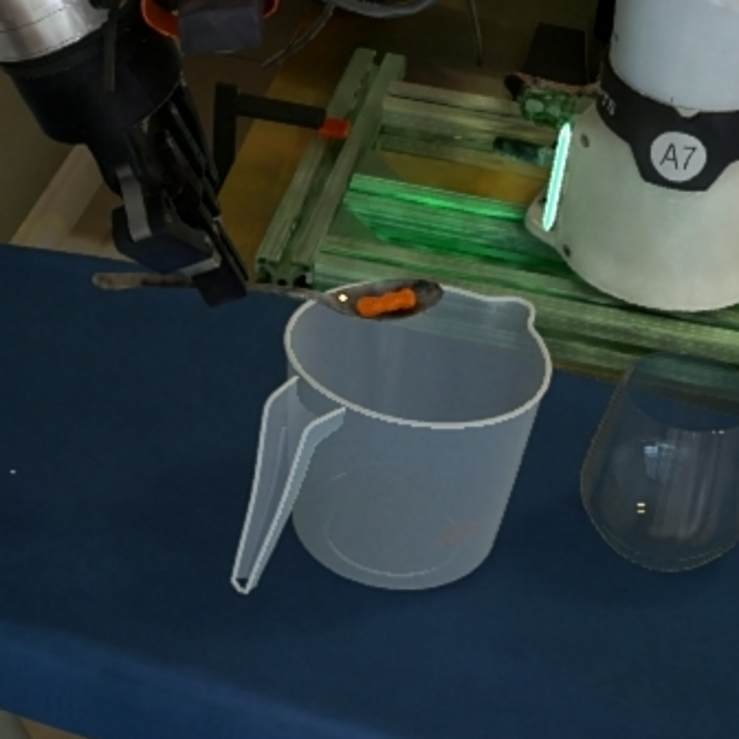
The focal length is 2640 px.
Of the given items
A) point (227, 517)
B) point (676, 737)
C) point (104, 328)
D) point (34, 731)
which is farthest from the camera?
point (34, 731)

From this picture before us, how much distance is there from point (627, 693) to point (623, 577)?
89mm

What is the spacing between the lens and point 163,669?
50.91 inches

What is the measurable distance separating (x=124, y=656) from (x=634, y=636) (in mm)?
259

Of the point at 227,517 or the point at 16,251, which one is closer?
the point at 227,517

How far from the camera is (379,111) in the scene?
1835 mm

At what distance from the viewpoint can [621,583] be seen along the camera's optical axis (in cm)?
137.6

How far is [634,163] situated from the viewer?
1625mm

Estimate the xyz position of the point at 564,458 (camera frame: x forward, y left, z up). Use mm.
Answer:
(1458, -108, -49)

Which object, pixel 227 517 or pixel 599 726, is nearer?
pixel 599 726

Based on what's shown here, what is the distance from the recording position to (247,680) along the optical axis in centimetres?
129.2

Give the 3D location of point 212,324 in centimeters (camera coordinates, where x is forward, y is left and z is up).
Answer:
(152.9, 9.1, 2.6)

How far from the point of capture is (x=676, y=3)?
154.9 cm

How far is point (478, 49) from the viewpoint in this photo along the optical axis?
6.007ft

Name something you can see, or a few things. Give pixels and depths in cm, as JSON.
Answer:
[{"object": "clear glass", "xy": [691, 484], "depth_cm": 133.2}, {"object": "silver spoon", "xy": [348, 304], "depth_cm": 132.2}, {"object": "translucent measuring cup", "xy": [418, 467], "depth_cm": 129.2}]

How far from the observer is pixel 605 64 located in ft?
5.327

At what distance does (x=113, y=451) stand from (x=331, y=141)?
44.0 centimetres

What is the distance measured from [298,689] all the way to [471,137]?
644 millimetres
